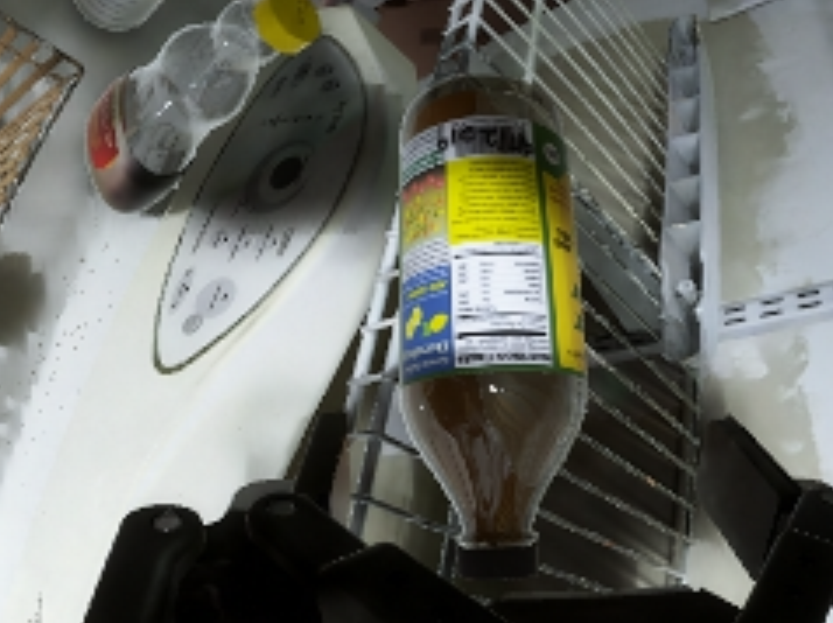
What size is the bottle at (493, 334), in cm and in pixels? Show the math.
True size ≈ 17.5 cm
Edges: (493, 74), (493, 549)
Apparent size = 549 - 74 = 475 px
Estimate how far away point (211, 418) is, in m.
0.449
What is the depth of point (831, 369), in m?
0.465
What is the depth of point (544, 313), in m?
0.236
